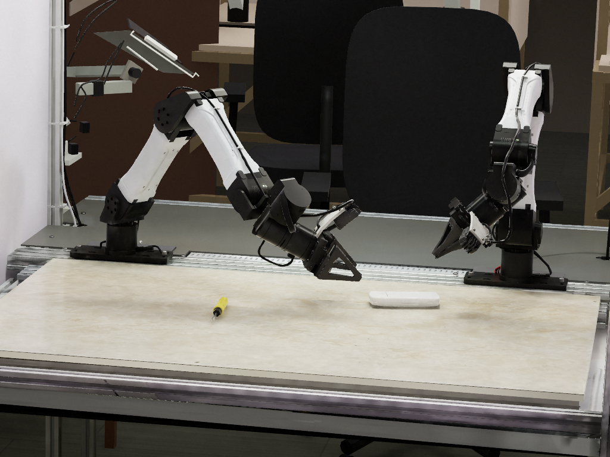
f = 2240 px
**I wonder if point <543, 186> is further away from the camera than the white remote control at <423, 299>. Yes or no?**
Yes

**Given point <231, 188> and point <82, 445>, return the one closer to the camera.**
Point <231, 188>

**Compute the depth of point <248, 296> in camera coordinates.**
4.23 metres

